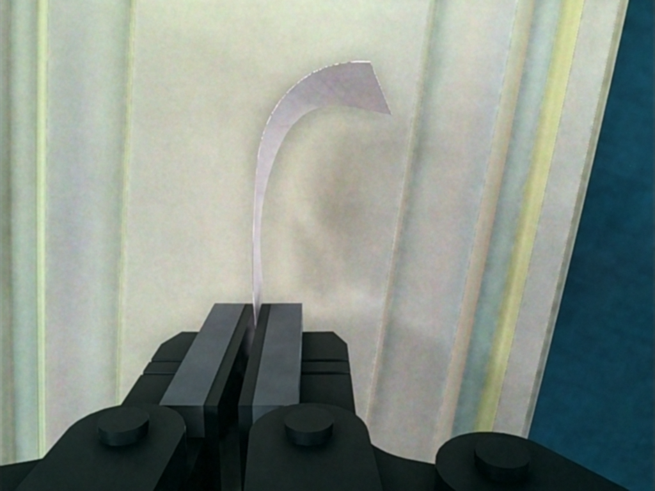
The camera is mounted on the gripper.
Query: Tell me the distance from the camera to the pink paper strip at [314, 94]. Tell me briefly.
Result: Somewhere near 9.5 cm.
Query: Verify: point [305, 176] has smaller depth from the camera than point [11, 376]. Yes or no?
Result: yes
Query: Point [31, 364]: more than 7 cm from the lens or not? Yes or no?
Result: yes
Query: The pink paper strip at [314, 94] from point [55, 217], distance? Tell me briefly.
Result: Approximately 6.4 cm.
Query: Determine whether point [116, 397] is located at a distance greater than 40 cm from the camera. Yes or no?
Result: no
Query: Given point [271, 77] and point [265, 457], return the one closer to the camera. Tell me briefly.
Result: point [265, 457]
